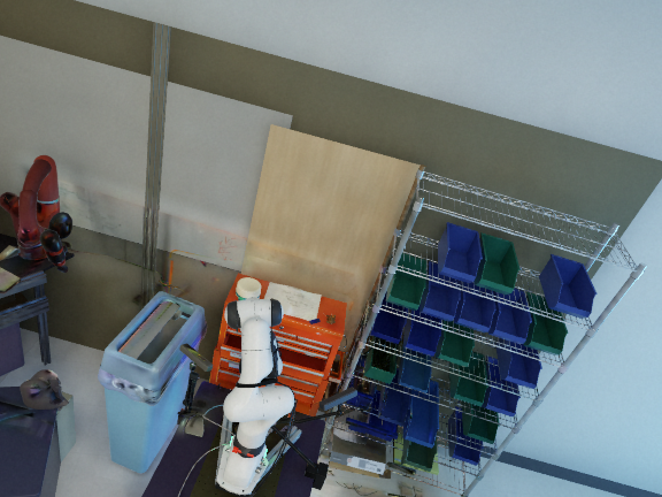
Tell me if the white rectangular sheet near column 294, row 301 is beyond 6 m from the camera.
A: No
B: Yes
A: No

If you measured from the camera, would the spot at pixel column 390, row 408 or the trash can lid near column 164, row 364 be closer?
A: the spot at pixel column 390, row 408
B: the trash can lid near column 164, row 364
B: the trash can lid near column 164, row 364

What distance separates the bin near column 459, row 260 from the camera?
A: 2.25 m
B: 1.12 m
A: 2.25 m

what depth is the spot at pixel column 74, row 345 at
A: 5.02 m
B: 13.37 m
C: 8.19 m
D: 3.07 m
D: 3.07 m

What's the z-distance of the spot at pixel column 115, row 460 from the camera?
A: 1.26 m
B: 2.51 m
B: 2.51 m

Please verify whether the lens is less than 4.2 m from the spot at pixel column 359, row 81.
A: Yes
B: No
A: Yes

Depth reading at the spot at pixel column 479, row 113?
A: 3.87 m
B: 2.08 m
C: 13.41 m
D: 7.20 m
B: 2.08 m

